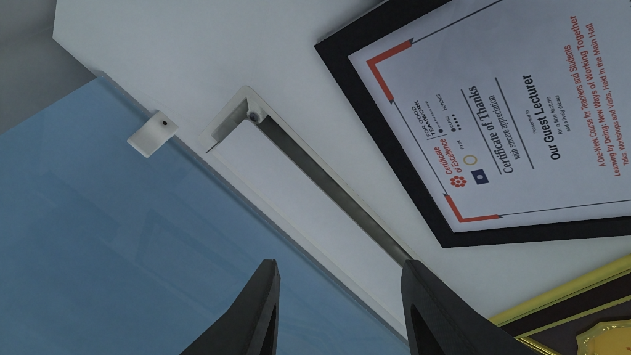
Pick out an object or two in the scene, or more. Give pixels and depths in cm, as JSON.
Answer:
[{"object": "cable tray lid", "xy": [287, 185], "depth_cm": 42.9}]

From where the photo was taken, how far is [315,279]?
517 millimetres

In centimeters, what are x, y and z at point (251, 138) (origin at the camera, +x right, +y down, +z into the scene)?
(-7.3, -4.4, 39.6)

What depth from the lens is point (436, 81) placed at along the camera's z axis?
10.29 inches

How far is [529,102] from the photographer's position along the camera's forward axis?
24.5cm

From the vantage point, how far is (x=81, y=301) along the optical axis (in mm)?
338

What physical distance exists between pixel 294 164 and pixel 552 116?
0.24m

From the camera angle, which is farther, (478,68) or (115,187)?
(115,187)

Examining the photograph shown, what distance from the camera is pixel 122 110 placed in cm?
42.5

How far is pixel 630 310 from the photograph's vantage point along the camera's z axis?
1.097ft

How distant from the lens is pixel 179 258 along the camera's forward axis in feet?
1.34

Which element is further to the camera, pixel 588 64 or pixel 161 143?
pixel 161 143

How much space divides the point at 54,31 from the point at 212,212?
28.4 cm

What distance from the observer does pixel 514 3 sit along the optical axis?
8.27 inches

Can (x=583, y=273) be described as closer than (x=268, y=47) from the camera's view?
No

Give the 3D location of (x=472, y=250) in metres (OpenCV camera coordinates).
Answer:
(0.172, 0.080, 0.381)

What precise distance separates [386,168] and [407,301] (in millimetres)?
243

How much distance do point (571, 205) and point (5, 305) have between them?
0.49 meters
